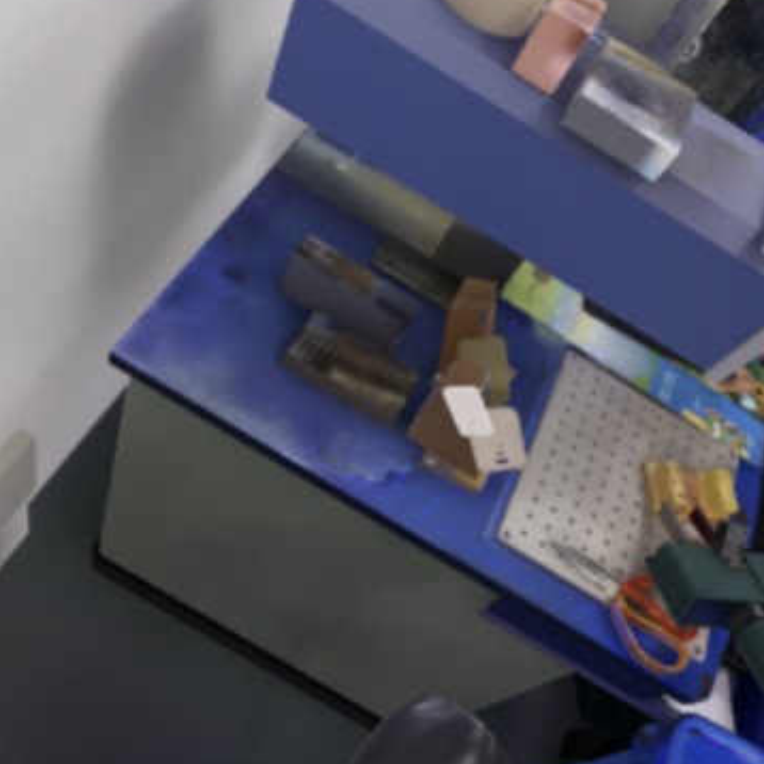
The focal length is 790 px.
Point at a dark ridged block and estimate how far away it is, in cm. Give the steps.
Pixel: (336, 365)
Opposite edges: (296, 336), (405, 402)
Size in pixels = sqrt((405 - 296)**2 + (402 - 336)**2) = 127 px
Physical size ~ 14.0 cm
Distance = focal length * physical size / size in pixels = 790 * 14.0 / 127 = 87.1 cm
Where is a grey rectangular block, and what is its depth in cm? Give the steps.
Pixel: (628, 116)
Opposite edges: (582, 78), (682, 142)
Size in pixels = sqrt((682 - 582)**2 + (142 - 78)**2) = 119 px
Physical size ~ 9.1 cm
Distance = focal length * physical size / size in pixels = 790 * 9.1 / 119 = 60.4 cm
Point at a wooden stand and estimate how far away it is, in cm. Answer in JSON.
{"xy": [451, 436], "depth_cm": 84.0}
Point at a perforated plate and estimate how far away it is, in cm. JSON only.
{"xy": [570, 491], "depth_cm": 92.2}
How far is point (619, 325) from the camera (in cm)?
108.8
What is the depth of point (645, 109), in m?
0.60
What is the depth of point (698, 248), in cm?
64.6
